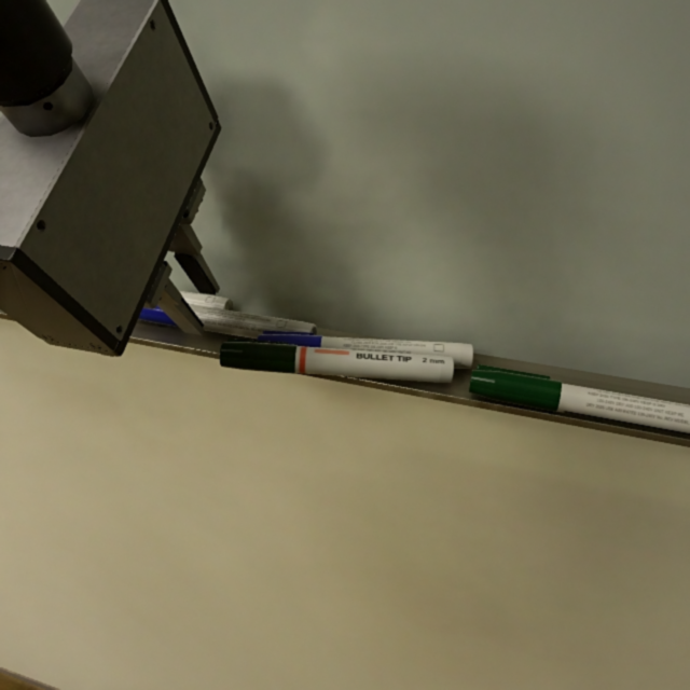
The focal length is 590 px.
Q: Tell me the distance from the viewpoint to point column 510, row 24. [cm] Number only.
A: 29
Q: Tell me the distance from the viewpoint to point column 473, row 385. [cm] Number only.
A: 34
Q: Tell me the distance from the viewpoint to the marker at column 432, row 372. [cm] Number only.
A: 35
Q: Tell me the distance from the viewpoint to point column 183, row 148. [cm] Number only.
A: 31
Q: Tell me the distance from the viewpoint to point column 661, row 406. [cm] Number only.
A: 32
